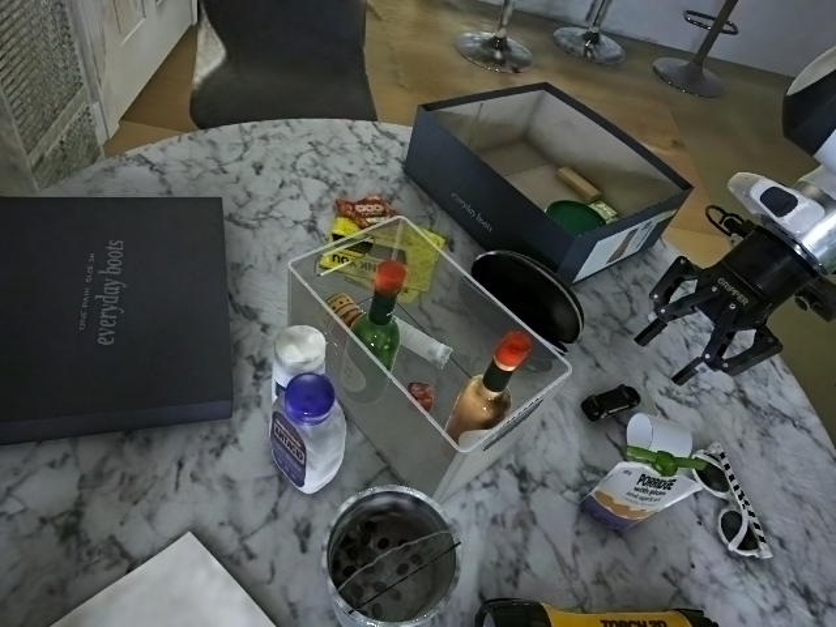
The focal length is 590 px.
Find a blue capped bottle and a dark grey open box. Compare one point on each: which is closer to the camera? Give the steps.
Blue capped bottle: pixel (308, 457), depth ~ 48.5 cm
Dark grey open box: pixel (491, 171), depth ~ 75.8 cm
Compare the depths: 48.5 < 75.8
Answer: blue capped bottle
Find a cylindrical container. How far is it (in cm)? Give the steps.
Location: (409, 514)
Opposite edges: (320, 555), (462, 555)
Size in pixels = 462 - 320 = 142 px
Actual size ~ 9.9 cm
Depth = focal length * actual size / size in pixels = 590 * 9.9 / 142 = 41.1 cm
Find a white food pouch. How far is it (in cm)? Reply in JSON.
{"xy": [634, 497], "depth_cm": 53.8}
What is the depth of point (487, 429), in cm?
53.4
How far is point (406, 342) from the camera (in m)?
0.664
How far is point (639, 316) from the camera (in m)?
0.804
